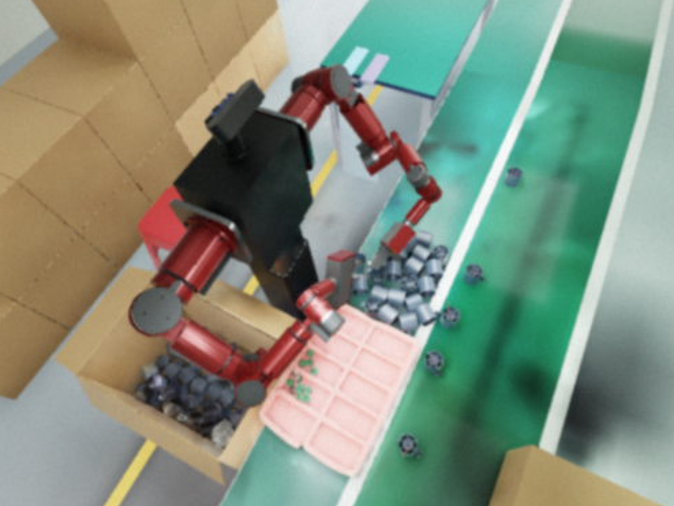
Q1. How far is the white rail at (500, 162) from where the picture was taken?
[A] 5.4 feet
[B] 10.3 feet
[C] 2.8 feet
A1. [A]

Q2. How far is the pink tray at (363, 360) from where the picture was taken?
[A] 2.1 feet
[B] 4.2 feet
A2. [B]

Q3. How far is the surface at (476, 63) from where the picture was taken?
[A] 4.0 feet
[B] 16.5 feet
[C] 10.3 feet
[D] 6.4 feet
A3. [D]

Q4. How far is the surface at (40, 349) from where the picture was taken?
[A] 6.8 feet
[B] 4.3 feet
[C] 2.8 feet
A4. [A]

Q5. How far is the surface at (119, 362) from where the picture was taken?
[A] 10.0 feet
[B] 4.9 feet
A5. [B]

Q6. How far is the surface at (452, 243) from where the picture was taken?
[A] 7.8 feet
[B] 4.9 feet
[C] 12.7 feet
A6. [B]

Q7. Can you tell if the surface at (77, 161) is closer to the camera than the surface at (251, 332)?
[A] Yes
[B] No
A7. [B]

